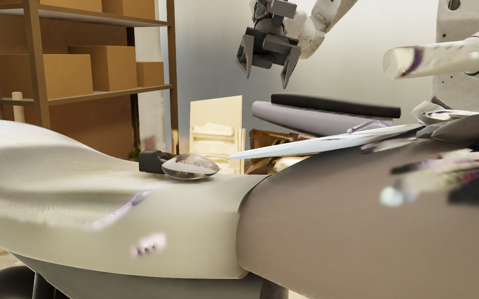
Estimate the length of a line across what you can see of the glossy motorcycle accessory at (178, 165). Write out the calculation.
Physical span ≈ 4.0 cm
Edges: (177, 178), (179, 155)
Apparent span = √((179 - 177)² + (178 - 155)²) = 23 px
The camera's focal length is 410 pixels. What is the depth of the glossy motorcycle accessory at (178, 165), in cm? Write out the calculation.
Depth = focal length × physical span / apparent span = 410 × 4.0 / 23 = 71.3 cm
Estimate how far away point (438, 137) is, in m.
0.474
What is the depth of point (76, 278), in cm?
71.6
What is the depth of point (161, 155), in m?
0.728
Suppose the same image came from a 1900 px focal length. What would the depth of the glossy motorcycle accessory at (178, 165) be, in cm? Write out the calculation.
Depth = focal length × physical span / apparent span = 1900 × 4.0 / 23 = 330.4 cm
